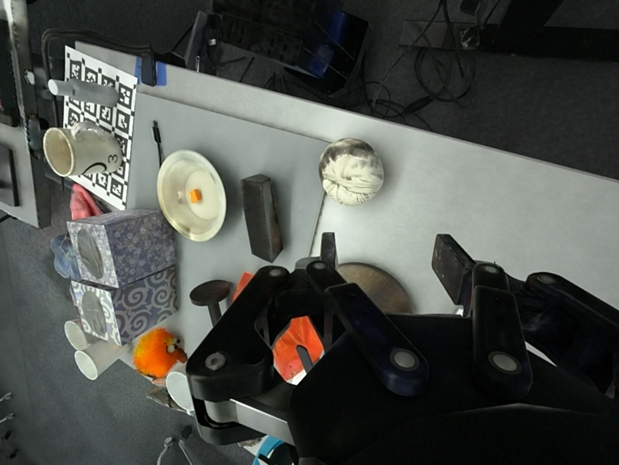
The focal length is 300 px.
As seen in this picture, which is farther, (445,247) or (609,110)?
(609,110)

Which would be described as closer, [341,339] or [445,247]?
[341,339]

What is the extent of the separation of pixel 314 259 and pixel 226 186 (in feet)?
1.352

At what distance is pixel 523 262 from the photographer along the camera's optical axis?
1.211 feet

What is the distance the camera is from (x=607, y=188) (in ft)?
1.050

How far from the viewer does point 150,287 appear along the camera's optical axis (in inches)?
22.82

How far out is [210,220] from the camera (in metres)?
0.545

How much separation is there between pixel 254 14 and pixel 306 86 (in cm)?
43.5

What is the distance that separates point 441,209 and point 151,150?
0.524m

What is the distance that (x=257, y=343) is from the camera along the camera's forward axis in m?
0.086

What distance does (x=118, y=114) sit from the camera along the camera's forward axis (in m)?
0.587

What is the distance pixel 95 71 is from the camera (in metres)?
0.583

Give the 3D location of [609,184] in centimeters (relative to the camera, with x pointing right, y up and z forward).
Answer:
(32.2, 5.2, 31.9)

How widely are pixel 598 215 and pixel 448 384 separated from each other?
0.385 metres

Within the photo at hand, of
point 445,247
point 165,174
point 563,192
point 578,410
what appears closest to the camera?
point 578,410

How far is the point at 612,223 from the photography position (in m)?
0.326

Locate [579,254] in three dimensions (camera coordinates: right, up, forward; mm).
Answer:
(314, -26, 344)

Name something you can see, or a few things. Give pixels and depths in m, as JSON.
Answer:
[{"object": "black box", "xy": [266, 231], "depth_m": 0.447}, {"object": "orange fluffy toy", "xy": [154, 358], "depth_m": 0.608}, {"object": "twine ball", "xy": [343, 163], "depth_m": 0.362}, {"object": "purple-grey floral tissue box", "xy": [118, 257], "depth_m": 0.499}, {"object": "white cup", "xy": [89, 355], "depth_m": 0.680}, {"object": "cream bowl", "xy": [180, 205], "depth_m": 0.556}]
